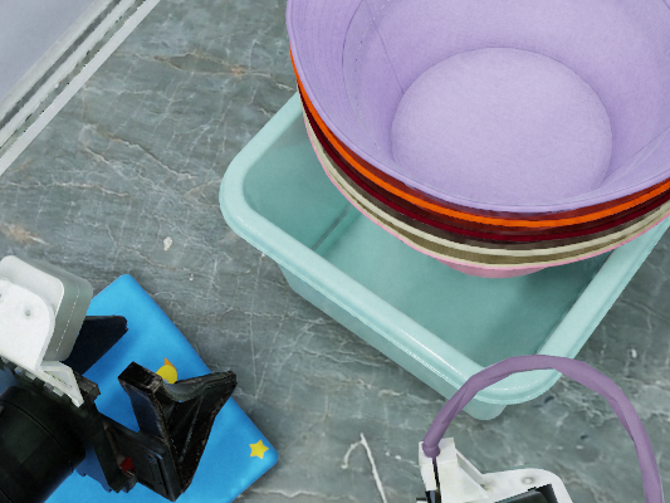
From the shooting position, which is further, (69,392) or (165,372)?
(165,372)

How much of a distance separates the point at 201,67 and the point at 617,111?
351 millimetres

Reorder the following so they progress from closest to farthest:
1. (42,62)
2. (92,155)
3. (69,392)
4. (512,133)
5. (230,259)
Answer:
(69,392) < (512,133) < (230,259) < (92,155) < (42,62)

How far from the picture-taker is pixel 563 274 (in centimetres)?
66.3

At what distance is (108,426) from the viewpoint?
524 millimetres

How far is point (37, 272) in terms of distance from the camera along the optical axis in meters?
0.458

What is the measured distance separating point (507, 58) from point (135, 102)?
313 millimetres

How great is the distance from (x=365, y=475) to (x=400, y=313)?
0.524 ft

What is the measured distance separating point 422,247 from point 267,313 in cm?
21.4

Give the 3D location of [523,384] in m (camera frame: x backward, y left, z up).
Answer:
(-0.479, -0.095, -0.067)

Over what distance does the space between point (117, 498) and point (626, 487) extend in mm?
322

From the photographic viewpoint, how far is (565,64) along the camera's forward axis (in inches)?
23.38

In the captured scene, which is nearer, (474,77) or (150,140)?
(474,77)

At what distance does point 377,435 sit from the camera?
626mm

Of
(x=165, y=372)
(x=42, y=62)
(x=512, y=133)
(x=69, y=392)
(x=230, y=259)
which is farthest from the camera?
(x=42, y=62)

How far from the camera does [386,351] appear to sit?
61.5cm

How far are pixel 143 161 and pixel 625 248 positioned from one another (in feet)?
1.262

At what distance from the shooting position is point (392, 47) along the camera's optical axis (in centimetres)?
56.9

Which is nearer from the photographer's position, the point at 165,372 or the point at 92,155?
the point at 165,372

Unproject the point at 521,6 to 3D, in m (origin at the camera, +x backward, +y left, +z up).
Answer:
(-0.581, -0.114, 0.149)

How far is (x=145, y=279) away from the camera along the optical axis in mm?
690

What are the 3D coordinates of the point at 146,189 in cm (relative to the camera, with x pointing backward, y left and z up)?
(-72.4, 14.4, 4.7)

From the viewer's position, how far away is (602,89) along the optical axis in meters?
0.578
